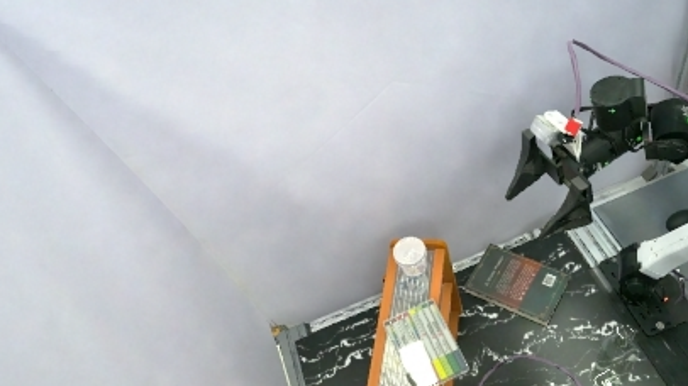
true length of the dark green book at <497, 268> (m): 0.2
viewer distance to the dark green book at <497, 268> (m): 1.3
